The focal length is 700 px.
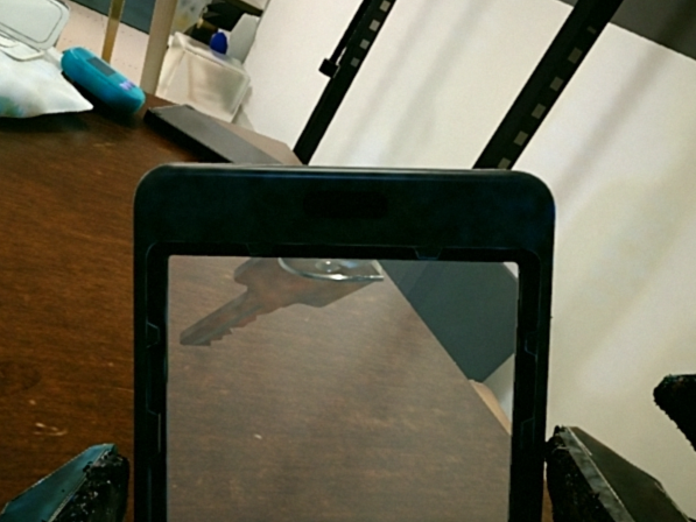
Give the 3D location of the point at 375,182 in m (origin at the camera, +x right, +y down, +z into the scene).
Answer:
(0.004, -0.012, 0.108)

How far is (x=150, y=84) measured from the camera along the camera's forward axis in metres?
1.766

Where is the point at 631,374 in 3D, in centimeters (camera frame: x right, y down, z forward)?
(52.4, 21.0, 130.5)

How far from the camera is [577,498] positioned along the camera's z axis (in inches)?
3.82

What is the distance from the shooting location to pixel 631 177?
1.420 m

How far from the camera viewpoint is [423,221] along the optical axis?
108 millimetres

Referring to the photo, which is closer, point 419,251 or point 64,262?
point 419,251

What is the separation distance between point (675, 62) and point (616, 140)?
185 millimetres

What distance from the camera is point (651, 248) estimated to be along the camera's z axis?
134.0 cm

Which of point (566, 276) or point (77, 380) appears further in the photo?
point (566, 276)

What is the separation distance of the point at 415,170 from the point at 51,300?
29.4 centimetres

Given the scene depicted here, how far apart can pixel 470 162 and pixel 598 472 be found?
180.7cm

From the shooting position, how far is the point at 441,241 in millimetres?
109

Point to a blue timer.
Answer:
(96, 82)

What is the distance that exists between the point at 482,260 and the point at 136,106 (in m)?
0.553

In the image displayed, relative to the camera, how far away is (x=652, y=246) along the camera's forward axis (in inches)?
52.71

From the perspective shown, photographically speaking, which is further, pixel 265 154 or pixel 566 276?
pixel 566 276

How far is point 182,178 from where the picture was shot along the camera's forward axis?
0.107 meters
